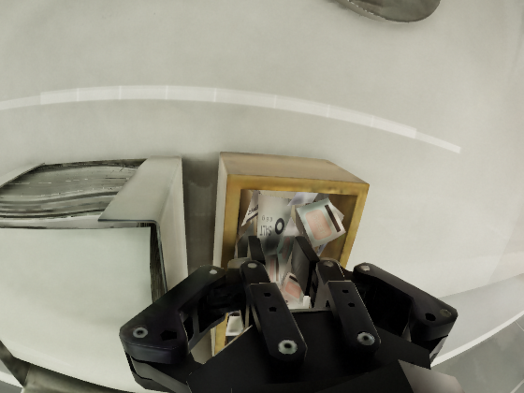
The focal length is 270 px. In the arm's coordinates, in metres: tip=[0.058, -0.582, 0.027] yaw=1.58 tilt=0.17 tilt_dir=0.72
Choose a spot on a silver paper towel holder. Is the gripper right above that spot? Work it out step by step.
Silver paper towel holder: pixel (383, 5)
Going straight down, the gripper lands at: (270, 239)
Gap right in the picture ≈ 0.092 m
Gap up in the picture ≈ 0.182 m
Picture right, in the arm's axes = (cos(yaw), sin(yaw)) = (cos(1.58), sin(1.58)) = (-0.009, 1.000)
Picture up, in the arm's axes = (-sin(yaw), cos(yaw)) = (-1.000, -0.009)
Move = gap right × picture right + gap up × picture up = 0.092 × (-0.009, 1.000) + 0.182 × (-1.000, -0.009) = (-0.183, 0.090) m
New position = tip + move = (0.058, -0.582) + (-0.183, 0.090) = (-0.125, -0.492) m
Length of the move = √((-0.183)² + 0.090²) = 0.204 m
Lined up (within 0.02 m)? 0.204 ≥ 0.02, so no
